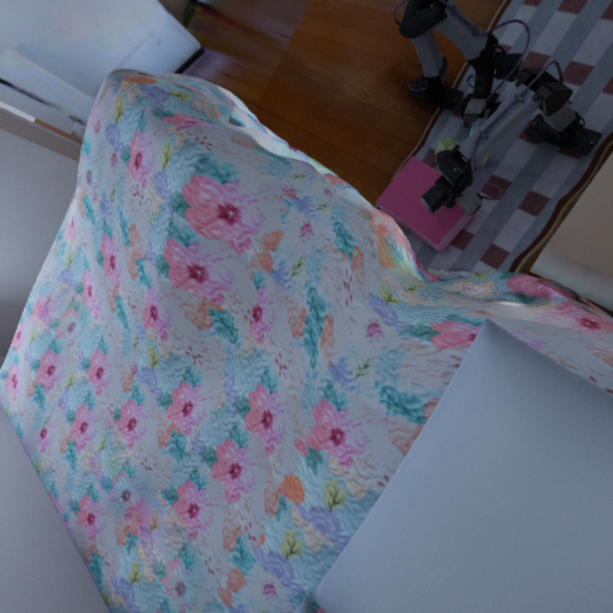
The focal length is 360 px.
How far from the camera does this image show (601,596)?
45.4 cm

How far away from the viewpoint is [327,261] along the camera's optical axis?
0.837 m

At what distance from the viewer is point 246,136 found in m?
1.005

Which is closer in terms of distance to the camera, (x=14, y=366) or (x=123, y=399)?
(x=123, y=399)

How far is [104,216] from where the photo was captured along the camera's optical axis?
3.442 ft

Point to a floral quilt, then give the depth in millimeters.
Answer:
(542,296), 789 millimeters

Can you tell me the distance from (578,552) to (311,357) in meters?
0.537

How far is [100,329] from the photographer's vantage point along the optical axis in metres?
1.199

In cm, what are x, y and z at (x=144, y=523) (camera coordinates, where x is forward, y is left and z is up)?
(104.7, 47.6, -63.6)

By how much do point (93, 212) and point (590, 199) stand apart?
1319mm

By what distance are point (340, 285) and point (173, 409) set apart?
0.605m

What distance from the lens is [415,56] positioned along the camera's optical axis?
1426mm

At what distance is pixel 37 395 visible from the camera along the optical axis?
135.1 cm

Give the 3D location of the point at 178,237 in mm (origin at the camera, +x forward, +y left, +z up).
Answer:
(871, 312, 169)

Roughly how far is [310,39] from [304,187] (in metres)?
1.234

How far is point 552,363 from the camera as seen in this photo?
21.91 inches

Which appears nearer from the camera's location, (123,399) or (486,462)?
(486,462)
